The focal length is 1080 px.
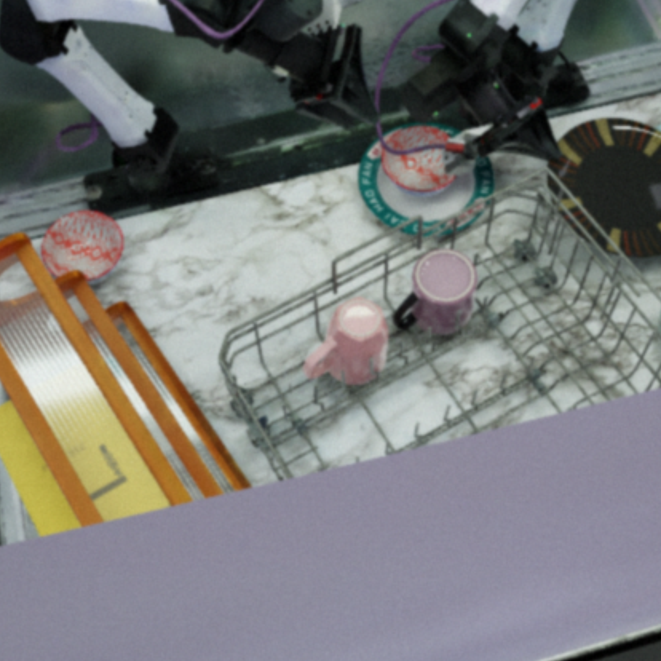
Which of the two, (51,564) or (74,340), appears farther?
(74,340)

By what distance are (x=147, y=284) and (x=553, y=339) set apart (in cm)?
58.5

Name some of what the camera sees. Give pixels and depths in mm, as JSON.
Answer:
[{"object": "pink mug", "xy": [355, 340], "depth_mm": 1363}, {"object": "grey wire dish rack", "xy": [241, 409], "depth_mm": 1398}, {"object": "orange-brown shelf rack", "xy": [131, 419], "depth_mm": 1163}]

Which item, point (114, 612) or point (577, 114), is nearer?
point (114, 612)

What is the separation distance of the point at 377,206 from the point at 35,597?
110.8 cm

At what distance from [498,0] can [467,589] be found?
862 mm

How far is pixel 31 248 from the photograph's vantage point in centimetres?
125.5

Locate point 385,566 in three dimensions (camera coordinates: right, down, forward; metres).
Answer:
(0.033, 0.141, 0.667)

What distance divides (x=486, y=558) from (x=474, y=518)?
108mm

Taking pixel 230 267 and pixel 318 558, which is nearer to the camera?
pixel 318 558

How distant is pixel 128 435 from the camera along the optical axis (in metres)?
1.16

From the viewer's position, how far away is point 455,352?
1.51 meters

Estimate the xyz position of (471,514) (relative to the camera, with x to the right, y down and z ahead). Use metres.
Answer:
(0.078, 0.101, 0.611)

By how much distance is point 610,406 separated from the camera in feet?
1.65

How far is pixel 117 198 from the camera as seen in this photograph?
5.325ft

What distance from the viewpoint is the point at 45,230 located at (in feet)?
5.28

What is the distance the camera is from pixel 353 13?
5.853 feet

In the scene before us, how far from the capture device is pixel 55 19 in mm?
1279
